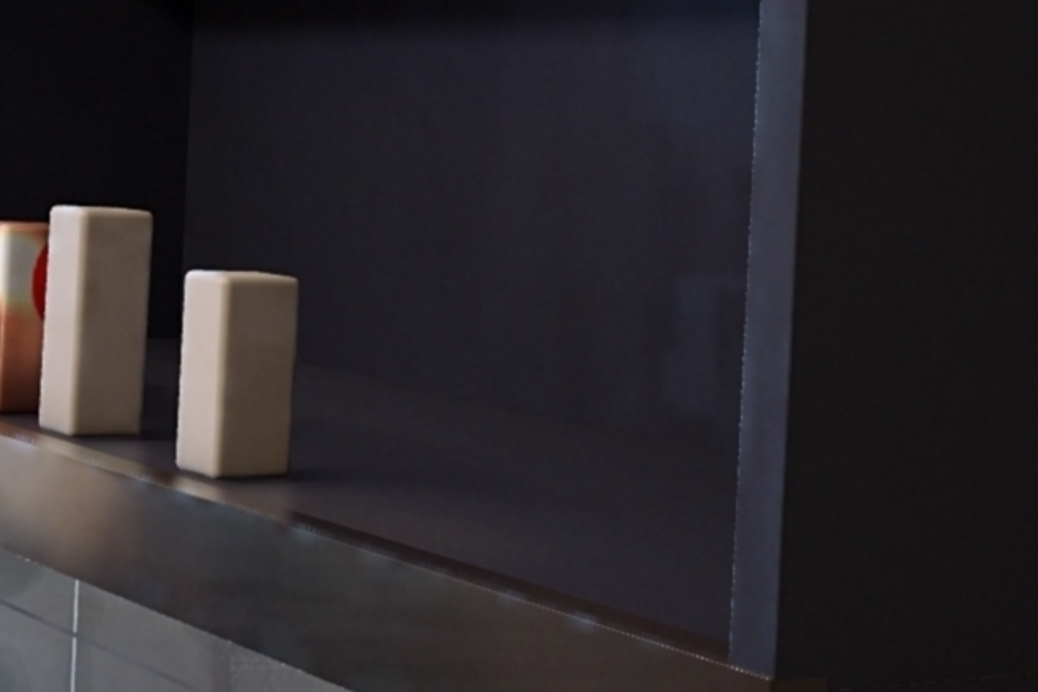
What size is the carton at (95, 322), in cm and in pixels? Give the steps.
Real size ≈ 9.9 cm
Edge pixels: (89, 437), (102, 207)
Apparent size = √((102 - 89)² + (437 - 207)²) = 230 px
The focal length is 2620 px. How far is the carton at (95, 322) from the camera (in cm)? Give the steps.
Depth = focal length · real size / apparent size = 2620 · 9.9 / 230 = 112.8 cm
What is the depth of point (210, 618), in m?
0.924
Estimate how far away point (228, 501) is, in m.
0.926
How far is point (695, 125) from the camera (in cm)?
123.9
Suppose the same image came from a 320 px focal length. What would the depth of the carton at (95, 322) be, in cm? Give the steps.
Depth = focal length · real size / apparent size = 320 · 9.9 / 230 = 13.8 cm
